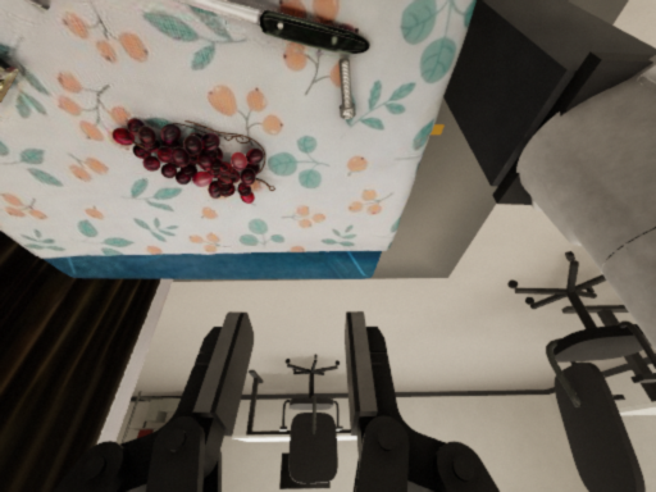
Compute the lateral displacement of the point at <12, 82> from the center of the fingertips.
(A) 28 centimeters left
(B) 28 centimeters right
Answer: A
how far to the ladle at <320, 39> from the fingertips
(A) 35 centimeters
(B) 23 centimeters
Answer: B
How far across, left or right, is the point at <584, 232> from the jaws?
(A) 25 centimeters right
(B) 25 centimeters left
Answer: A
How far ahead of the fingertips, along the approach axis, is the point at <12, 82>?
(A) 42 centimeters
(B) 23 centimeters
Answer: B
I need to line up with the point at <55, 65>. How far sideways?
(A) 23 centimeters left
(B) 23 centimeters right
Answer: A
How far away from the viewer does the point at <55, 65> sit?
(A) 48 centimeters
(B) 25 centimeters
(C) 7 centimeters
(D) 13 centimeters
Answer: B
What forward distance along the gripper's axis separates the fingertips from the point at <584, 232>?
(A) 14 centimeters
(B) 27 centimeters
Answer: A
